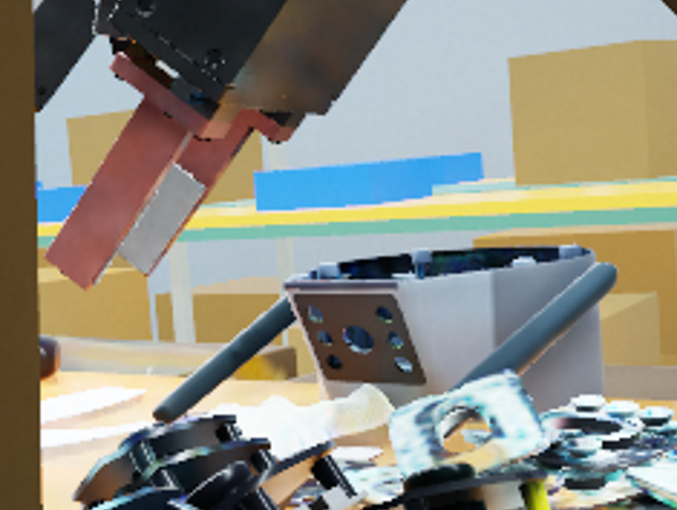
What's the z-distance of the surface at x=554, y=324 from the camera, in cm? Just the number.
53.6
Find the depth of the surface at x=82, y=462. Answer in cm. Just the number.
53.5
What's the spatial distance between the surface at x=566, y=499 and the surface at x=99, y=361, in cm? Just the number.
167.0
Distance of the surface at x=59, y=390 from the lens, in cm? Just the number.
72.2
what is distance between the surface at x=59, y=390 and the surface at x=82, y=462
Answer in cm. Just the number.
19.3
